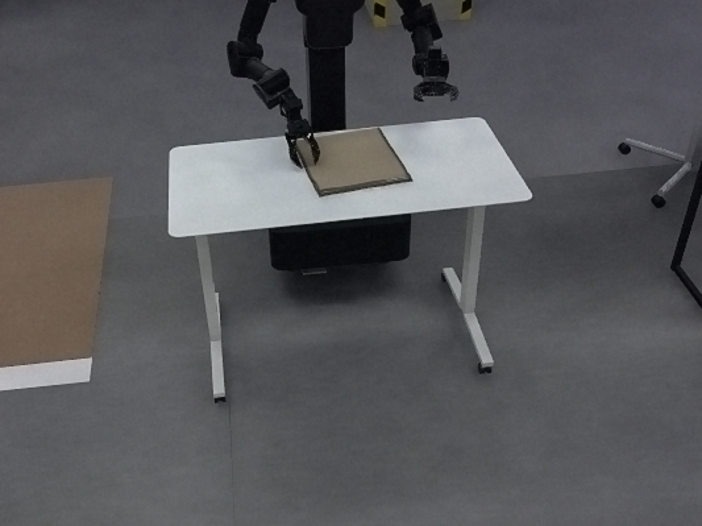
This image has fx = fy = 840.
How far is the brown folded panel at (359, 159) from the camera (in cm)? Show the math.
Physical size ~ 33.5 cm
Endpoints: (305, 169), (396, 153)
Apparent size = sqrt((396 - 305)**2 + (169 - 153)**2) = 92 px
Depth = focal length * physical size / apparent size = 840 * 33.5 / 92 = 305.9 cm
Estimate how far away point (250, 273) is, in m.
3.78
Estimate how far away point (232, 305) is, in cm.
361.5
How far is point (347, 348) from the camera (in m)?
3.37
